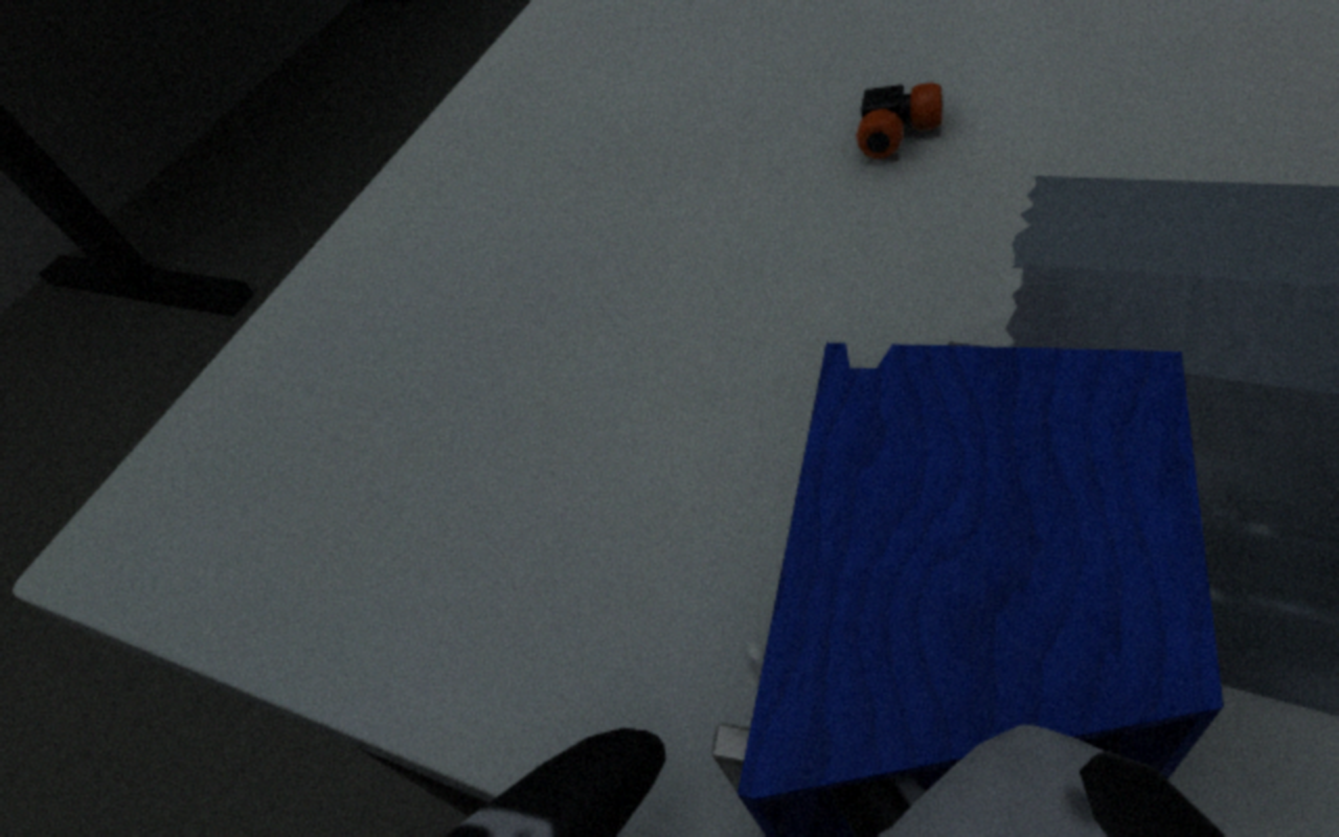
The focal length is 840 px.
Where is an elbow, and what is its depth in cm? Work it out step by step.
Pixel: (886, 126)
Opposite edges: (860, 123), (943, 117)
Span in the image = sqrt((943 - 860)^2 + (123 - 117)^2) = 83 px
Real span: about 3.4 cm
Distance = focal length * real span / span in the image = 840 * 3.4 / 83 = 34.4 cm
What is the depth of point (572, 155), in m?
0.40
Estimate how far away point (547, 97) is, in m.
0.44
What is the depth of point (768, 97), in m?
0.39
